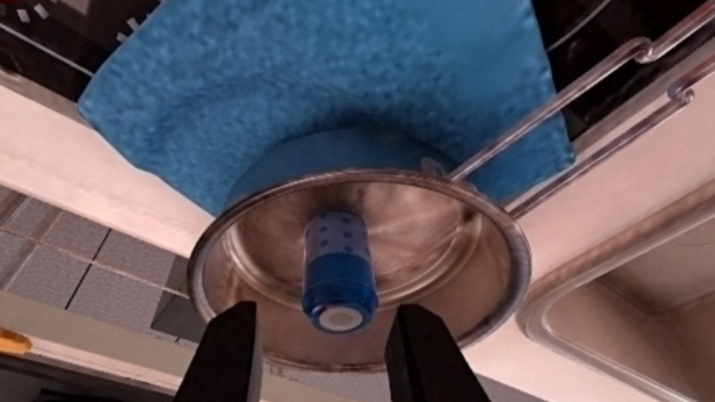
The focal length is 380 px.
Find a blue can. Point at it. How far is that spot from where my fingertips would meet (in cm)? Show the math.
Where the fingertips would meet: pixel (324, 317), depth ≈ 10.8 cm
Blue can: pixel (343, 250), depth ≈ 10.9 cm
Ahead = object depth - fingertip depth = 10.9 - 10.8 = 0.1 cm
Right of the fingertips ≈ 0.6 cm
Down from the fingertips ≈ -1.9 cm
Total distance = √(ahead² + right² + down²) = √(0.1² + 0.6² + (-1.9)²) = 2.0 cm
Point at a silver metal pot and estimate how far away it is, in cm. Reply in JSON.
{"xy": [399, 201], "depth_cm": 12.2}
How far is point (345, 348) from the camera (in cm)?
14.9
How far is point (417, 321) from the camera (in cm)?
9.5
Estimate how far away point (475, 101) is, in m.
0.099
